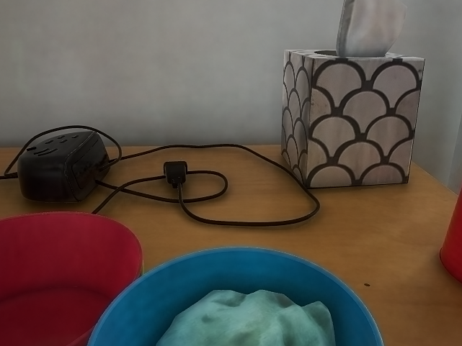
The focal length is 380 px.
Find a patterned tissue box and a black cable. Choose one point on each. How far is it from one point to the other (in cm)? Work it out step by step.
Patterned tissue box: pixel (334, 96), depth ≈ 35.6 cm
Black cable: pixel (176, 178), depth ≈ 36.8 cm
Gap across the image ≈ 17.1 cm
Depth gap = 36.8 - 35.6 = 1.2 cm
Distance = √(gap across the image² + depth gap²) = √(17.1² + 1.2²) = 17.1 cm
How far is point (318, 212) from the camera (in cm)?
33.4
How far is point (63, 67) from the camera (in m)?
0.512
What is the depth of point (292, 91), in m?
0.411
